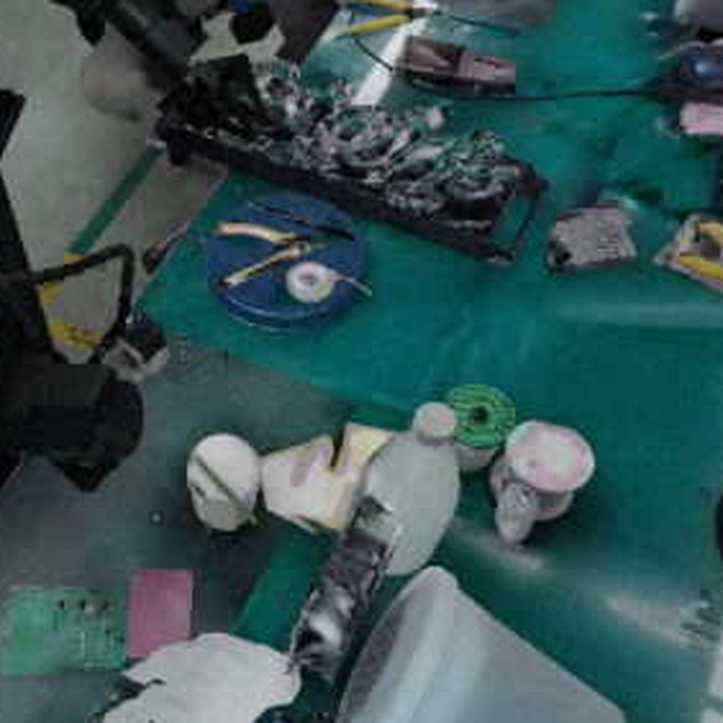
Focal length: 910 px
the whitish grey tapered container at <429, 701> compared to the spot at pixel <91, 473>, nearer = the whitish grey tapered container at <429, 701>
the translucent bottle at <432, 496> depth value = 71.5 centimeters
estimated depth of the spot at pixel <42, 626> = 75.5 centimeters
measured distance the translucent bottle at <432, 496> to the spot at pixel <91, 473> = 27.1 centimeters
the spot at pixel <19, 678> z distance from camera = 73.1 centimeters
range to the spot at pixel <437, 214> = 107.1 centimeters
